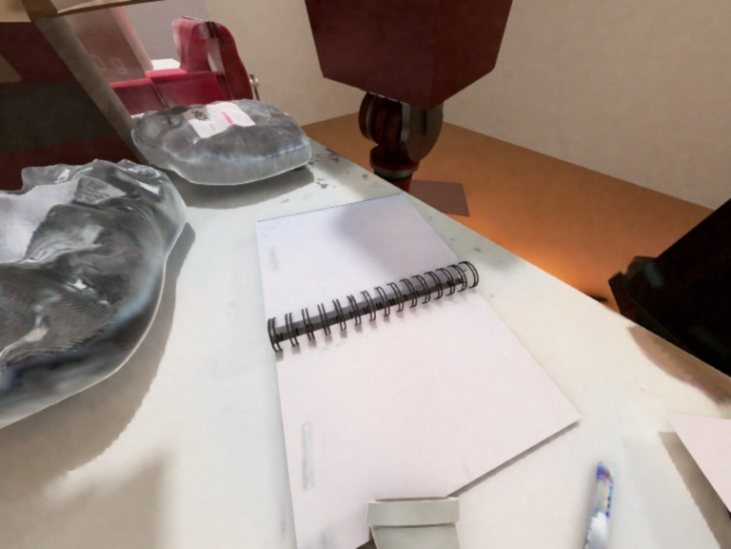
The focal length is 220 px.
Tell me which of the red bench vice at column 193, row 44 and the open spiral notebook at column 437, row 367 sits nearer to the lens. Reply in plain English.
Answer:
Checking the red bench vice at column 193, row 44 against the open spiral notebook at column 437, row 367, the one with less depth is the open spiral notebook.
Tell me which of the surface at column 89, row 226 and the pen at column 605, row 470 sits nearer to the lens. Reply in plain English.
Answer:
Checking the surface at column 89, row 226 against the pen at column 605, row 470, the one with less depth is the pen at column 605, row 470.
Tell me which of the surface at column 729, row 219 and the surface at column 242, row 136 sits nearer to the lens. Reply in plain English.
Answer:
Checking the surface at column 729, row 219 against the surface at column 242, row 136, the one with less depth is the surface at column 242, row 136.
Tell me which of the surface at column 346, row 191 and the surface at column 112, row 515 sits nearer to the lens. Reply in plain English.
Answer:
Checking the surface at column 346, row 191 against the surface at column 112, row 515, the one with less depth is the surface at column 112, row 515.
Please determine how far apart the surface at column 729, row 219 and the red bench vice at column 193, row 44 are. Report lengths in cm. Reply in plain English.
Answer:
The red bench vice at column 193, row 44 lies at a distance from the surface at column 729, row 219 of about 122.3 centimeters.
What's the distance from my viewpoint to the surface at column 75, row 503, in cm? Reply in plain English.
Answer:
The estimated depth of the surface at column 75, row 503 from the camera is 12.8 centimeters.
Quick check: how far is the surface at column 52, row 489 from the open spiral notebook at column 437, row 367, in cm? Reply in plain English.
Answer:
The estimated distance from the open spiral notebook at column 437, row 367 to the surface at column 52, row 489 is 25.0 centimeters.
